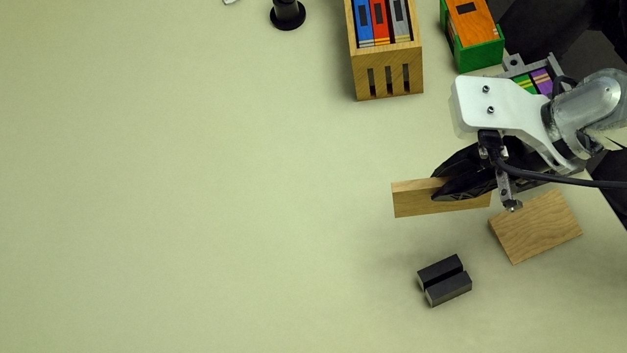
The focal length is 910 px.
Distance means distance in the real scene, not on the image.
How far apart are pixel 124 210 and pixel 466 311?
0.39 metres

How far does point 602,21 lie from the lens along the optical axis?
3.922 feet

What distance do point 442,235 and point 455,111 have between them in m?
0.26

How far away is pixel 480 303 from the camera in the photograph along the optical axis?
2.951 feet

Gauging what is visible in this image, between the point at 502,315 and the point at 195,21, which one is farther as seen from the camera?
the point at 195,21

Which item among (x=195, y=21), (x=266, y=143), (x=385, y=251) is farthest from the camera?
(x=195, y=21)

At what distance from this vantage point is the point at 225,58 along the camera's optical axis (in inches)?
42.55

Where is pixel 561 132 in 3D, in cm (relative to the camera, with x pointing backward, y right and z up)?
(-72.7, 19.9, 3.5)

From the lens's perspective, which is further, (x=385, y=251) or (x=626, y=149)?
(x=626, y=149)

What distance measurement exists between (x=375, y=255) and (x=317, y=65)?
251mm

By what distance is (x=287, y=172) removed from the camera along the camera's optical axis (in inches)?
39.24

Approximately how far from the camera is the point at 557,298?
2.926 ft

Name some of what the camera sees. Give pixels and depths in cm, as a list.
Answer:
- small box [485,51]: 99.9 cm
- light brown slab [538,221]: 92.4 cm

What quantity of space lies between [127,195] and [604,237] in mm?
511

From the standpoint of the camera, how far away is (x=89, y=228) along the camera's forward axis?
99.6 cm

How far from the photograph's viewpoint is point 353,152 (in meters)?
1.00

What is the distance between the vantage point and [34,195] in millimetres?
1024

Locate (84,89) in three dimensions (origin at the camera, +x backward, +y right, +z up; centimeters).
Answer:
(-108.5, -27.4, 10.3)
